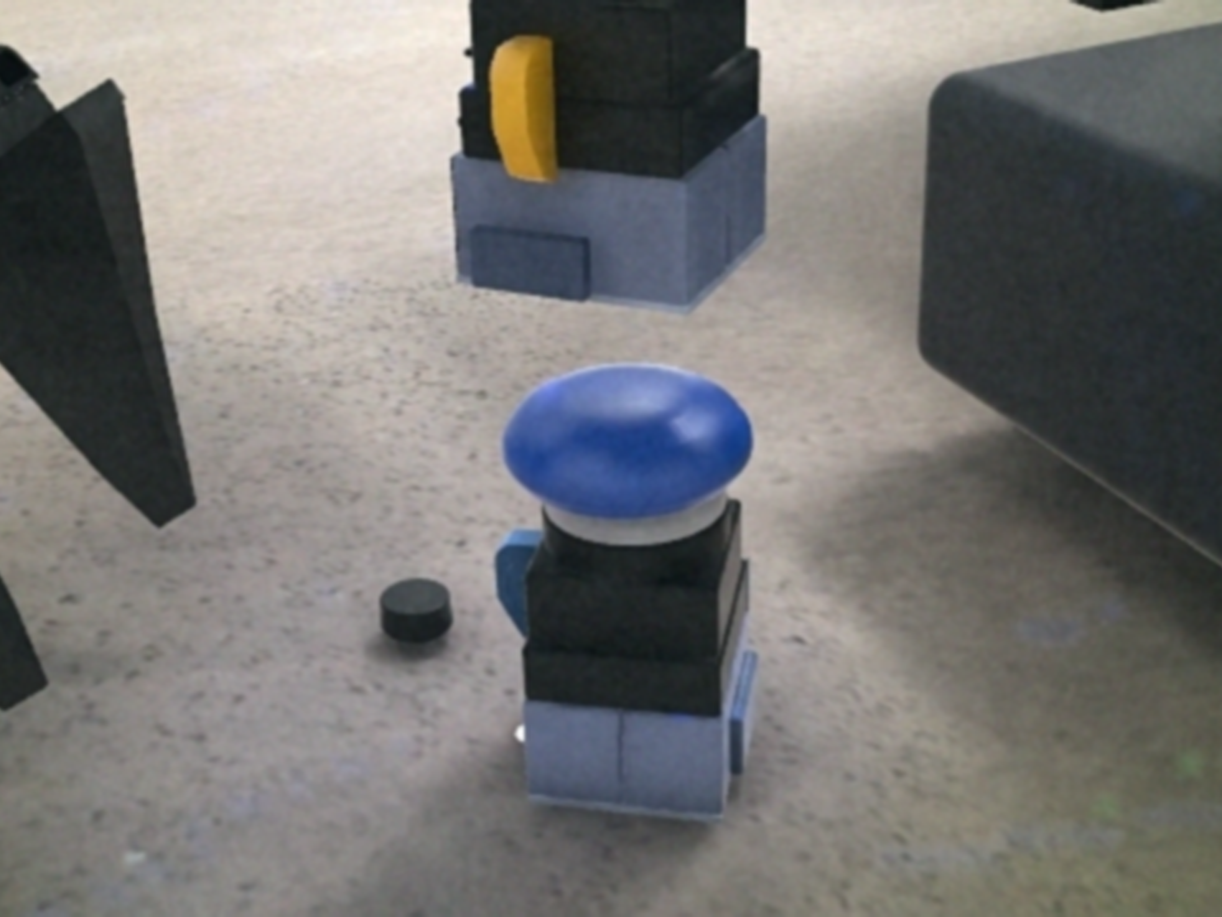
<question>What does the black cap measure across?</question>
<answer>Best guess: 0.014 m.</answer>
<question>Range to the black cap?</question>
<answer>0.369 m from the camera.</answer>
